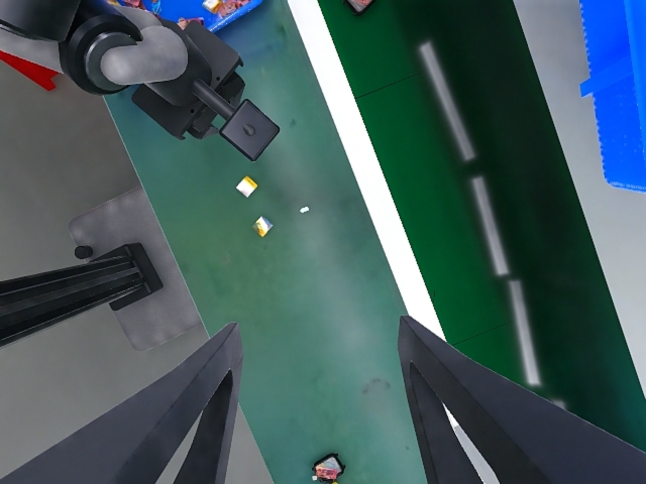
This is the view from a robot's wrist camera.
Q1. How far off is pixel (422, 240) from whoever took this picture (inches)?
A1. 21.2

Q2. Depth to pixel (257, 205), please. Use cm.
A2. 52.4

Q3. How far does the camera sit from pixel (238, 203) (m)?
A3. 0.523

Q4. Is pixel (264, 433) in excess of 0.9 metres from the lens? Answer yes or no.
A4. no

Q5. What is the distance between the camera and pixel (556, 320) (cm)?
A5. 55.5

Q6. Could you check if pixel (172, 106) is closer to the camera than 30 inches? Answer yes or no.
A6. yes

